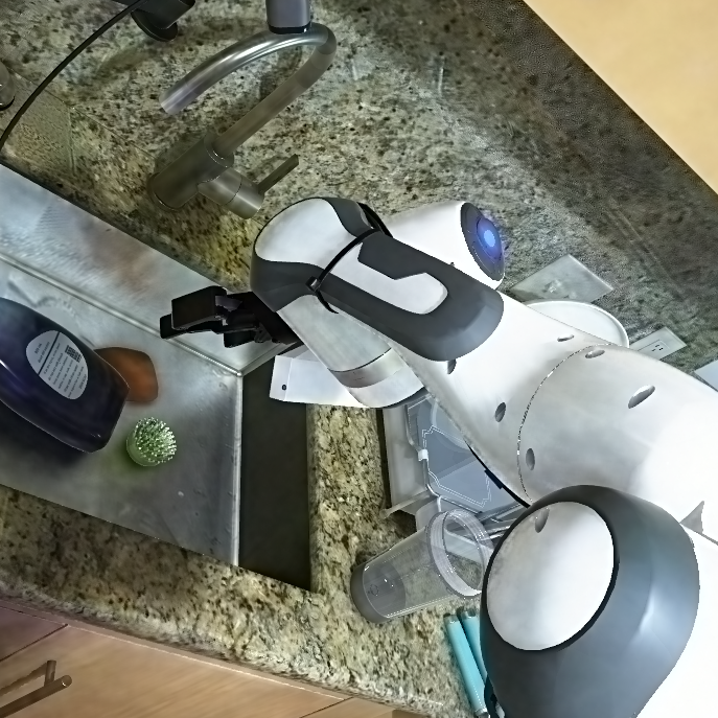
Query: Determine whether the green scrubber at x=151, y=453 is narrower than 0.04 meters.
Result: no
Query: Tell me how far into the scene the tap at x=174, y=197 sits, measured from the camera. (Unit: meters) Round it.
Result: 1.3 meters
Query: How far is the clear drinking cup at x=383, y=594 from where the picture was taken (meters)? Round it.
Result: 1.2 meters
